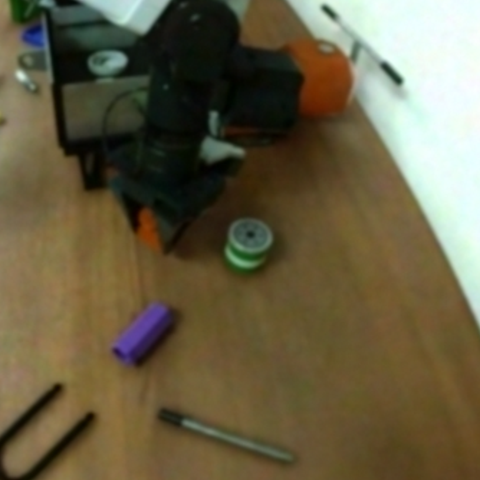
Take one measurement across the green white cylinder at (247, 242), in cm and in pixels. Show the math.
True span ≈ 6.0 cm
Edge pixels: (238, 271), (255, 220)
Span in the image = √((255 − 238)² + (271 − 220)²) = 54 px
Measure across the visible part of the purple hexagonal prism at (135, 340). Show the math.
True span ≈ 6.8 cm
Edge pixels: (119, 359), (165, 309)
Span in the image = √((165 − 119)² + (359 − 309)²) = 68 px
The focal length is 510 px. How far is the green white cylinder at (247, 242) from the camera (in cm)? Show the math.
Depth = focal length × true span / span in the image = 510 × 6.0 / 54 = 56.7 cm
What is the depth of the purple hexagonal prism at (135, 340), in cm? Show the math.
Depth = focal length × true span / span in the image = 510 × 6.8 / 68 = 51.0 cm
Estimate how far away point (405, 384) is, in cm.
50.2
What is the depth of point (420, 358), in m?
0.521
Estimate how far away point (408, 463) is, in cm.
45.1
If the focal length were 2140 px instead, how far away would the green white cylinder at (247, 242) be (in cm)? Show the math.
Depth = focal length × true span / span in the image = 2140 × 6.0 / 54 = 237.8 cm
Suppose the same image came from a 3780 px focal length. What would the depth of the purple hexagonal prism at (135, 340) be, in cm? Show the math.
Depth = focal length × true span / span in the image = 3780 × 6.8 / 68 = 378.0 cm
